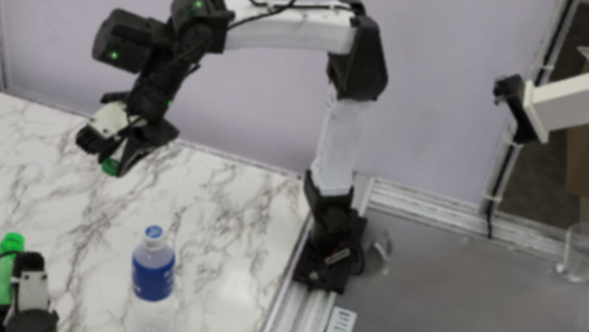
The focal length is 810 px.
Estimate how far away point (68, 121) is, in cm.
160.8
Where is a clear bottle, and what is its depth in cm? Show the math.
Location: (150, 291)
Edges: (132, 291), (174, 291)
Apparent size = 174 - 132 = 42 px
Physical size ~ 6.1 cm
Depth = focal length * physical size / apparent size = 810 * 6.1 / 42 = 117.6 cm
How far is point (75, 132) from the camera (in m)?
1.58
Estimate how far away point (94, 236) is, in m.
1.38
